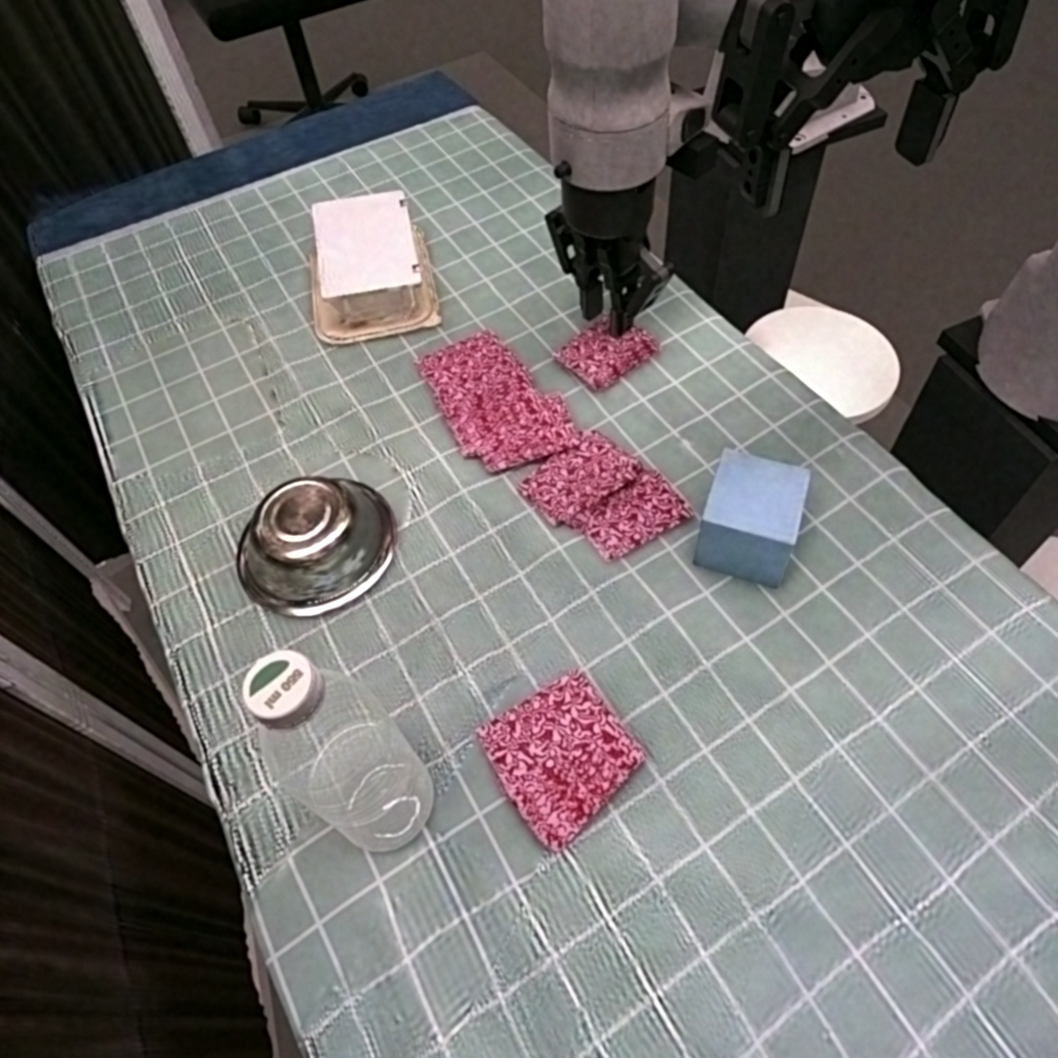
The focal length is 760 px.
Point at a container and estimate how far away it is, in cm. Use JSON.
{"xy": [374, 271], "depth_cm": 76.2}
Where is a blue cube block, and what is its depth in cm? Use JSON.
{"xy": [752, 540], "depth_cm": 55.6}
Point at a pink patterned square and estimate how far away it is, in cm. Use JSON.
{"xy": [660, 503], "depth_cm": 64.6}
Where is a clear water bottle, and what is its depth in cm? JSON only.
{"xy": [353, 771], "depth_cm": 38.3}
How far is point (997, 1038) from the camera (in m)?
0.427
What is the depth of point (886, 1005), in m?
0.438
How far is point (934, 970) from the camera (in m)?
0.447
